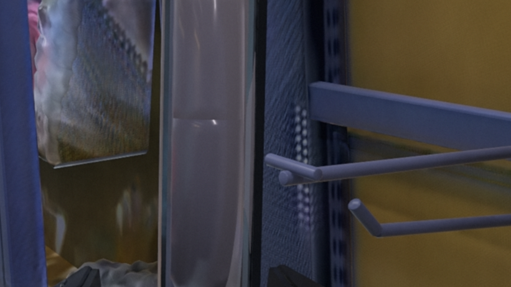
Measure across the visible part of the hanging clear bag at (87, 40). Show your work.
Actual span ~ 10.1 cm
Edges: (38, 38), (153, 43)
Span in pixels = sqrt((153 - 38)**2 + (43 - 38)**2) = 115 px
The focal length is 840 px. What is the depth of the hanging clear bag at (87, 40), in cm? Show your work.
Depth = focal length * actual span / span in pixels = 840 * 10.1 / 115 = 73.8 cm
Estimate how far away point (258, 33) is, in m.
0.095
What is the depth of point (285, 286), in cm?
12.0
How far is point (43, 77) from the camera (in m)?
0.722
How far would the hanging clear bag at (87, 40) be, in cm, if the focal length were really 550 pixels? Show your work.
Depth = focal length * actual span / span in pixels = 550 * 10.1 / 115 = 48.3 cm
